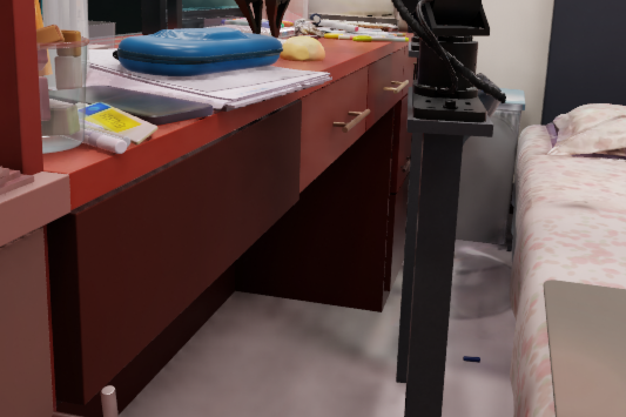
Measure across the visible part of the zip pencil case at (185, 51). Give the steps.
Real size ≈ 20.7 cm
Endpoints: (112, 55), (282, 48)
Apparent size = sqrt((282 - 112)^2 + (55 - 48)^2) = 170 px
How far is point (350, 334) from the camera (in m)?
1.686
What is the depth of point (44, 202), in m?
0.383
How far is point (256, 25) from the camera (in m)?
1.106
